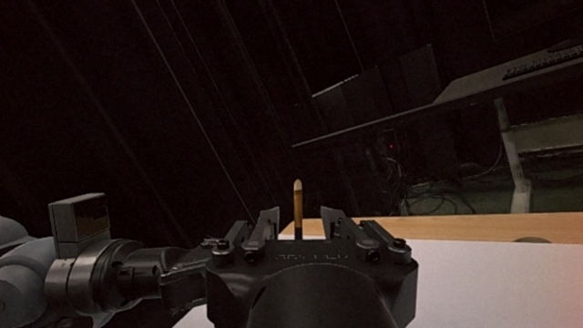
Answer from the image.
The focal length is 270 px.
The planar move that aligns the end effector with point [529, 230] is 35 cm right and 8 cm down.
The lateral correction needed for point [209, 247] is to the left.
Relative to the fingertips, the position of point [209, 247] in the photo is lower.
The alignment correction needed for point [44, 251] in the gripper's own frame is 27 cm left and 6 cm down.
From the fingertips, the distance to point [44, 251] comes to 29 cm.
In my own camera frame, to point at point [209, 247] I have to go down.
